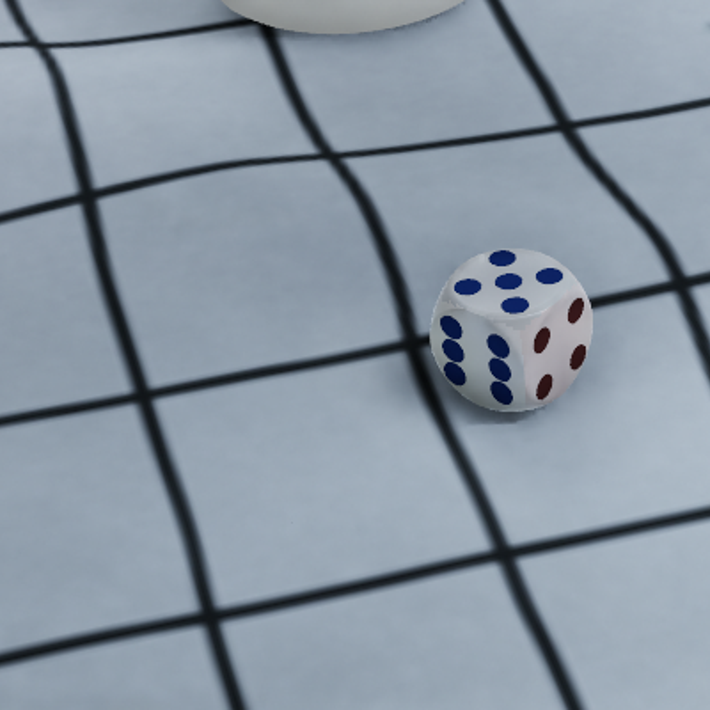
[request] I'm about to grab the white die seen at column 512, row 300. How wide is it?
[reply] 2.2 cm.
